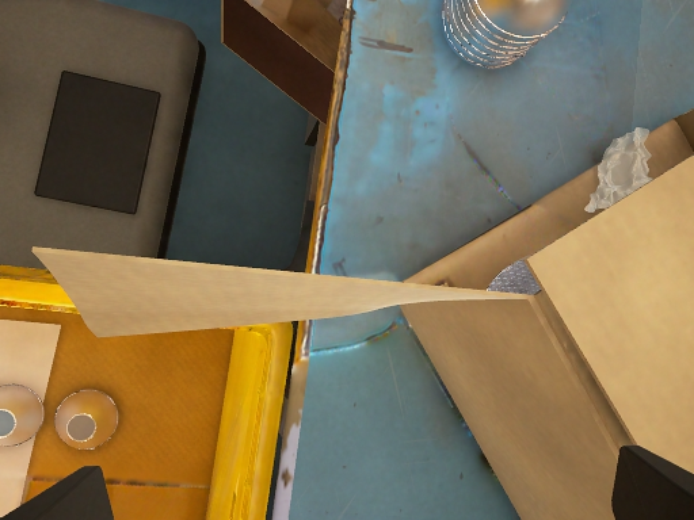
Distance of the spot at (465, 499) from the lens?
A) 71.4 centimeters
B) 15.3 centimeters
C) 25.6 centimeters
D) 42.8 centimeters
D

Who is nearer to the camera, the lamp reflector at (109, 415) or the stacked reflector at (490, 29)?
A) the lamp reflector
B) the stacked reflector
B

Check whether the distance from the camera to the spot at (240, 125) exceeds 60 centimeters.
A) Yes
B) No
A

between the spot at (447, 516) and the spot at (26, 77) which is further from camera
A) the spot at (26, 77)
B) the spot at (447, 516)
A

